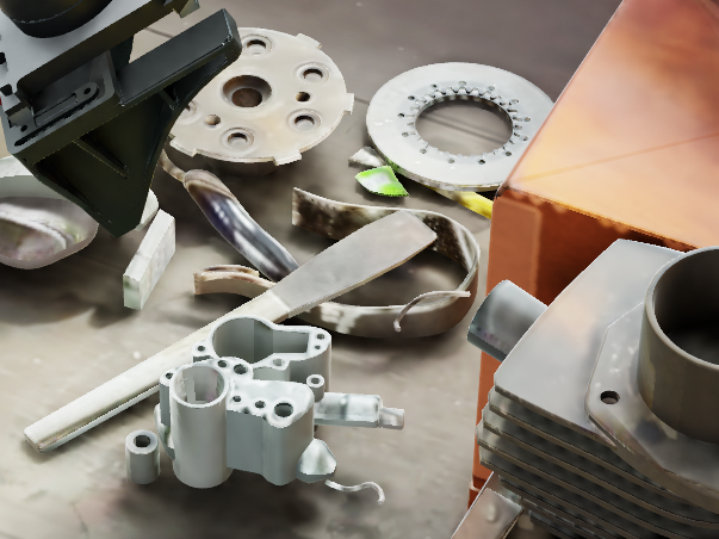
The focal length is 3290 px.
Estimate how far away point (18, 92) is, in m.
1.288
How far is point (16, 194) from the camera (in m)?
1.732
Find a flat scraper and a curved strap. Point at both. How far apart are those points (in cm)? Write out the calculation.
Flat scraper: at (348, 261), depth ~ 170.7 cm
Curved strap: at (369, 322), depth ~ 169.4 cm
Gap across the image ~ 3.3 cm
Depth gap = 170.7 - 169.4 = 1.3 cm
Straight-line distance = sqrt(gap across the image**2 + depth gap**2) = sqrt(3.3**2 + 1.3**2) = 3.5 cm
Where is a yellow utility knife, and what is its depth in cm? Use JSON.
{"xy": [477, 204], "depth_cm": 176.8}
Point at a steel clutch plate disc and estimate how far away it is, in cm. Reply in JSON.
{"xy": [487, 81], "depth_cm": 184.0}
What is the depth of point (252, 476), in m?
1.631
